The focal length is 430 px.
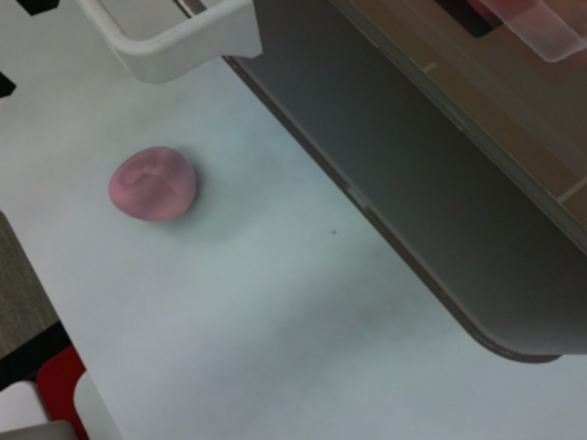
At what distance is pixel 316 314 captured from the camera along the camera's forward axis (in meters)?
0.338

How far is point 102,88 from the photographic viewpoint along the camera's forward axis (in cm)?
43.3

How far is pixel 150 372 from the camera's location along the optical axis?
34.2 centimetres

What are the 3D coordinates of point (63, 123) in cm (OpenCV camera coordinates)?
(-21.5, -9.1, 42.6)

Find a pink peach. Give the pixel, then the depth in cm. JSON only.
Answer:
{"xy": [154, 171], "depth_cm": 33.9}

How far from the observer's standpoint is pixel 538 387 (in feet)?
0.981

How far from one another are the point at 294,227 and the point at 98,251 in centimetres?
16.8

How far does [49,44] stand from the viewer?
459 mm

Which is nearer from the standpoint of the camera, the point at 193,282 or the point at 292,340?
the point at 292,340

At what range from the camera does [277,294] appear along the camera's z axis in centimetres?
34.7

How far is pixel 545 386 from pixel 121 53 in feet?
1.098

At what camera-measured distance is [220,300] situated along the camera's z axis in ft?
1.155

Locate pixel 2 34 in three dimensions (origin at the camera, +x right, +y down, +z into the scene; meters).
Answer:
(-0.298, -0.191, 0.471)

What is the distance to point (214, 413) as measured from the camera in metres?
0.326

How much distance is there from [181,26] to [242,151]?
28.5 centimetres

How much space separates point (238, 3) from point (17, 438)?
0.765m

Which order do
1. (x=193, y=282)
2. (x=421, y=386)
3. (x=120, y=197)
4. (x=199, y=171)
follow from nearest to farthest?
(x=421, y=386) < (x=120, y=197) < (x=193, y=282) < (x=199, y=171)

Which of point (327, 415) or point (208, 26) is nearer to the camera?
point (208, 26)
